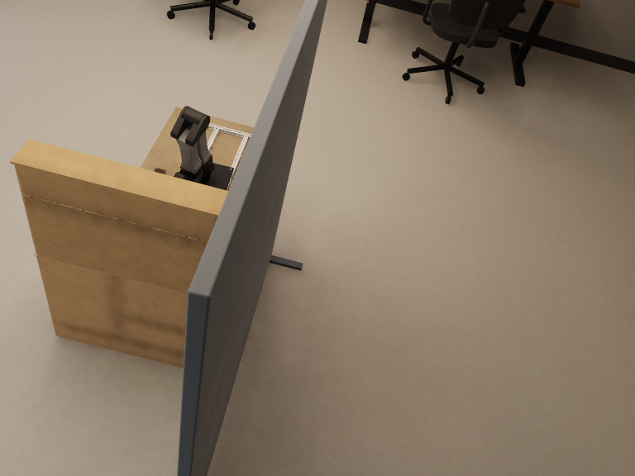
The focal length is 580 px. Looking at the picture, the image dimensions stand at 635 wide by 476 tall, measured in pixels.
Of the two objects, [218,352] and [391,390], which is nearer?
[218,352]

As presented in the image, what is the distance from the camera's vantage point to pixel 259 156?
1064mm

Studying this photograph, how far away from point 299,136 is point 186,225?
1946 millimetres

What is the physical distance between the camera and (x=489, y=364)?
276.2cm

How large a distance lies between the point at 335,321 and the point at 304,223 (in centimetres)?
63.4

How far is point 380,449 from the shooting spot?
7.778 feet

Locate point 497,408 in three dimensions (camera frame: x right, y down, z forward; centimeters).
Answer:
(81.0, 76.9, 260.7)

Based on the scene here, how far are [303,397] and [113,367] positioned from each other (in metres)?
0.80

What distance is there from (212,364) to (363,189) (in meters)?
2.37

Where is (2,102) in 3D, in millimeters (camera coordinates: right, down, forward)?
(-1793, -768, 3291)

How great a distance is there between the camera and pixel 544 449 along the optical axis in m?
2.52

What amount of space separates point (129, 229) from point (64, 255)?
32.8cm

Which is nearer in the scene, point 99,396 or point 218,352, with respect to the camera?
point 218,352

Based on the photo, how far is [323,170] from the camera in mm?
3456

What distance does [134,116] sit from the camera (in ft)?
11.29

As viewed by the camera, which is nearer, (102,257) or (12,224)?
(102,257)

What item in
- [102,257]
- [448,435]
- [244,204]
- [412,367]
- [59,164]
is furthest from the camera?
[412,367]

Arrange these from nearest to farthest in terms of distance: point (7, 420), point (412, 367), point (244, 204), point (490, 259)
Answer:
point (244, 204), point (7, 420), point (412, 367), point (490, 259)

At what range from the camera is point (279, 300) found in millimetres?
2764

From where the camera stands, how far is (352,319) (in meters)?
2.77

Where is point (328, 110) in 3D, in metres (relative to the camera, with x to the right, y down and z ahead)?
(0.075, -0.855, 3.875)

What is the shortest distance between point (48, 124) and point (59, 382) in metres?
1.62

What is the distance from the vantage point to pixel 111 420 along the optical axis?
2.23m
